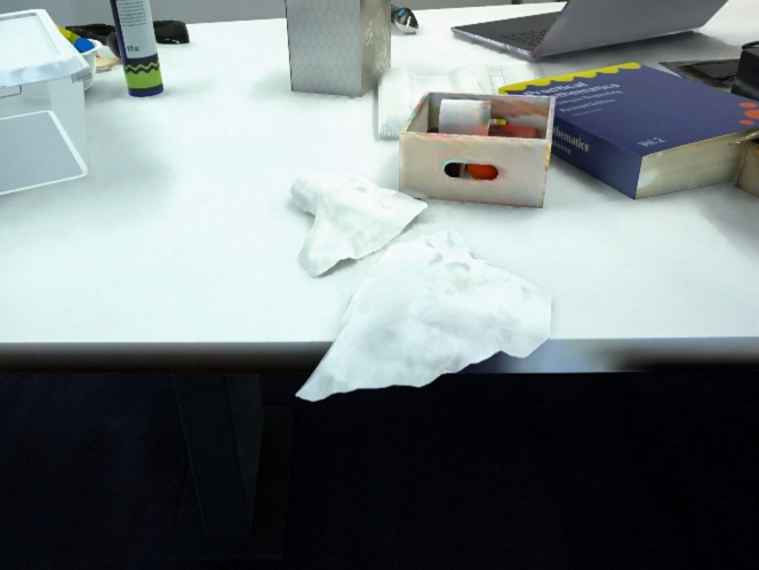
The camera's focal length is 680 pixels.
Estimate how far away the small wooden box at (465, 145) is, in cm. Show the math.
Actual size ≈ 13.0 cm
Edges: (398, 140), (549, 152)
Size in the image = √((549 − 398)² + (152 − 140)²) = 151 px
Depth = focal length × actual size ÷ size in the image = 680 × 13.0 ÷ 151 = 58.5 cm
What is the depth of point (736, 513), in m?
1.21
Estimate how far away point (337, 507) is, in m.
1.26
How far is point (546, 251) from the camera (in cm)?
53.8
